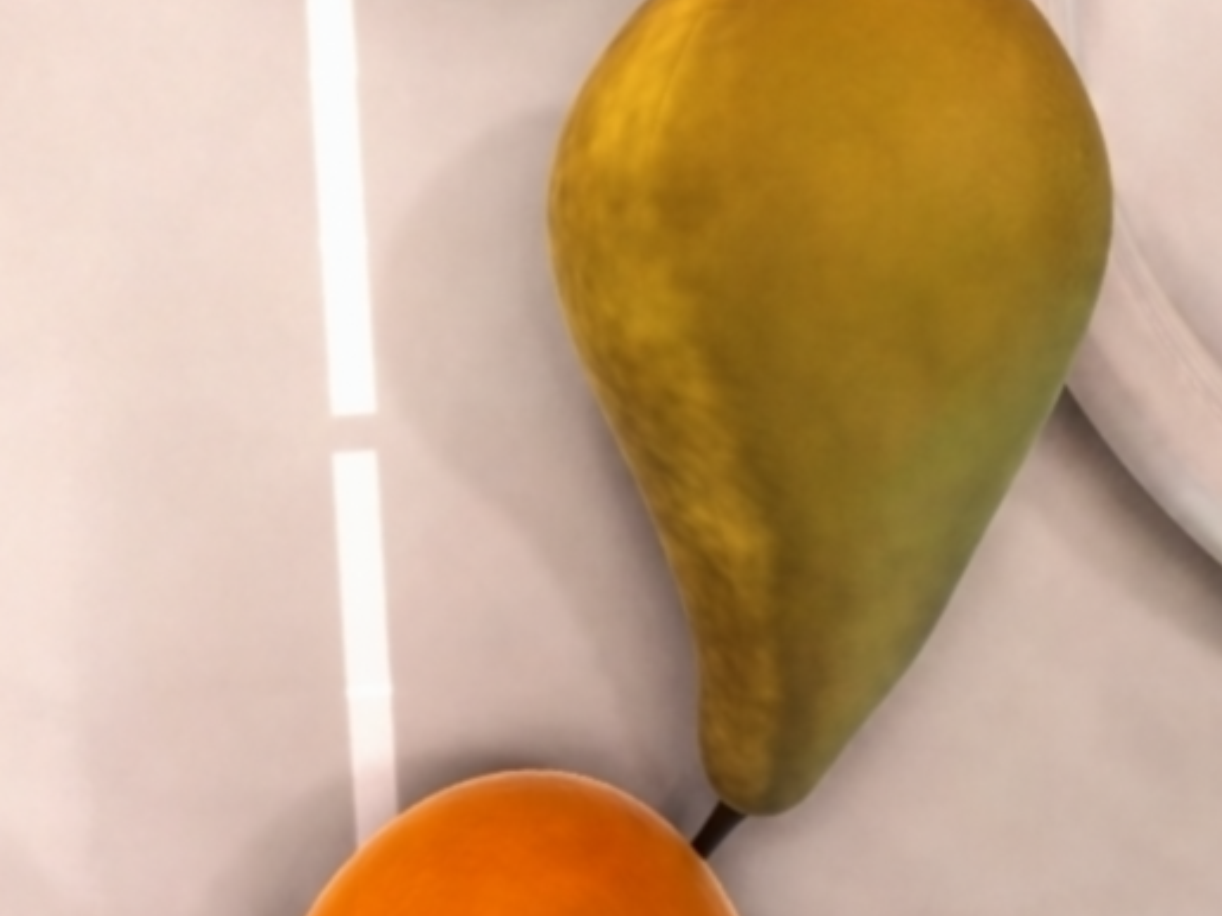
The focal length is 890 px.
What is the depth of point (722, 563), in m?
0.11
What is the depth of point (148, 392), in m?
0.14
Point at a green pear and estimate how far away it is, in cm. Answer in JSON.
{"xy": [805, 214], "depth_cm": 8.0}
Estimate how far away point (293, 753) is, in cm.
14.0
